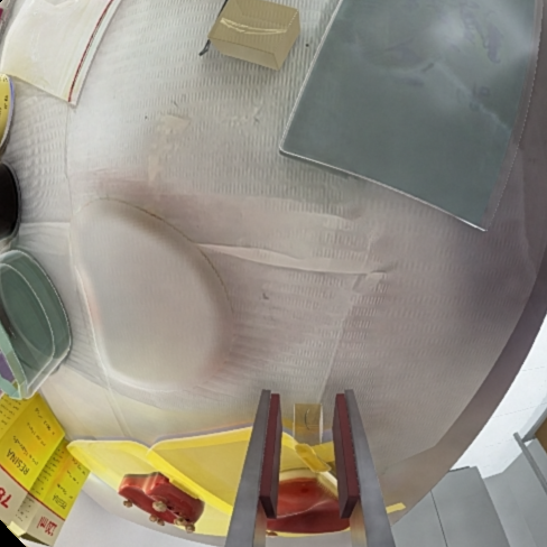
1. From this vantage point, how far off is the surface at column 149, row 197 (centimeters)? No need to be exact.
approx. 9 cm
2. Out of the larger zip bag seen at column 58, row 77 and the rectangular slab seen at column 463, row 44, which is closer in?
the rectangular slab
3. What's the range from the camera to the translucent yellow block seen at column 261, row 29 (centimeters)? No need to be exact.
approx. 5 cm
